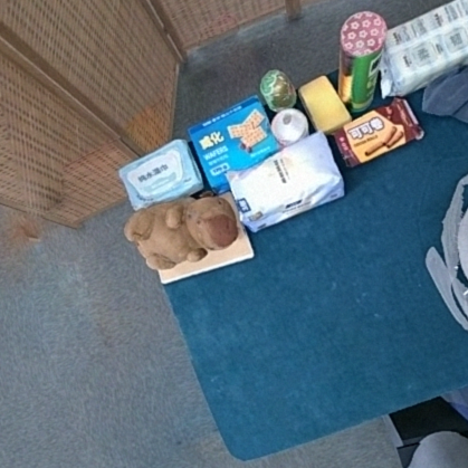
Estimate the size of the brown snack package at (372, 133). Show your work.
True span ≈ 16.1 cm
Endpoints: (339, 149), (414, 115)
Span in the image = sqrt((414 - 339)^2 + (149 - 115)^2) = 82 px
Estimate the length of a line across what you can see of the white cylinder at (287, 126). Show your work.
True span ≈ 7.3 cm
Endpoints: (272, 134), (305, 118)
Span in the image = sqrt((305 - 272)^2 + (134 - 118)^2) = 37 px
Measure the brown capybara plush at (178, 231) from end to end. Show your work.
True span ≈ 20.9 cm
Endpoints: (136, 243), (235, 216)
Span in the image = sqrt((235 - 136)^2 + (243 - 216)^2) = 103 px
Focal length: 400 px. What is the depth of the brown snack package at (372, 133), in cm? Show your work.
Distance = focal length * true span / span in the image = 400 * 16.1 / 82 = 78.5 cm
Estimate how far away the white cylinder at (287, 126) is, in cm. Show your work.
Distance = focal length * true span / span in the image = 400 * 7.3 / 37 = 78.9 cm
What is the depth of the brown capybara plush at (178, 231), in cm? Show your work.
Distance = focal length * true span / span in the image = 400 * 20.9 / 103 = 81.2 cm
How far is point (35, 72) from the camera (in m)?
0.921
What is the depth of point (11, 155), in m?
1.176
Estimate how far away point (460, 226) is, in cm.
76.0
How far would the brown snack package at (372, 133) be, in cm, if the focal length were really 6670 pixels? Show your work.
Distance = focal length * true span / span in the image = 6670 * 16.1 / 82 = 1309.6 cm
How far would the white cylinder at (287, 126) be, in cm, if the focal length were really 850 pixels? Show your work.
Distance = focal length * true span / span in the image = 850 * 7.3 / 37 = 167.7 cm
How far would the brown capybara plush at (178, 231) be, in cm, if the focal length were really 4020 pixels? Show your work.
Distance = focal length * true span / span in the image = 4020 * 20.9 / 103 = 815.7 cm
